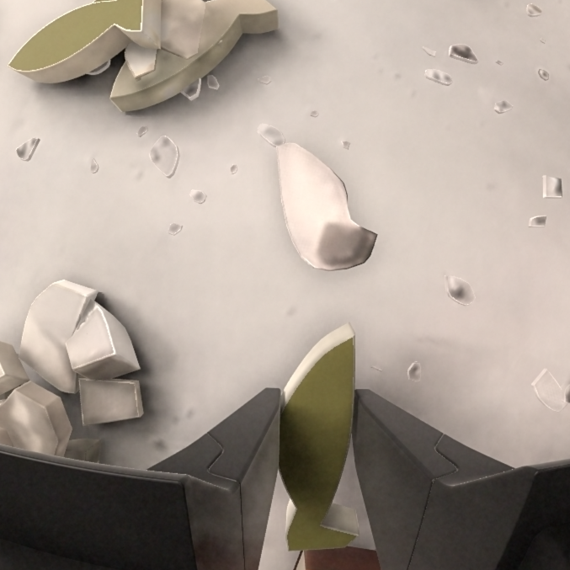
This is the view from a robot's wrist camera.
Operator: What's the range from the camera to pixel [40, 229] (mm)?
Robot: 125mm
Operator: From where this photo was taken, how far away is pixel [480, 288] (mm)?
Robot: 125mm
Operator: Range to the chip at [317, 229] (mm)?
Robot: 120mm
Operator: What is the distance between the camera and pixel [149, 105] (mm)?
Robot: 124mm
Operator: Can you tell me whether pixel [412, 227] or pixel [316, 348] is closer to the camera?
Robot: pixel [316, 348]
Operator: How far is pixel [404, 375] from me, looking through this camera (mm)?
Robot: 124mm
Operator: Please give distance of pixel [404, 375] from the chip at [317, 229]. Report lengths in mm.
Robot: 52mm
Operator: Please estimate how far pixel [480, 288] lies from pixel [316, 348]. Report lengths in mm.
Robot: 60mm
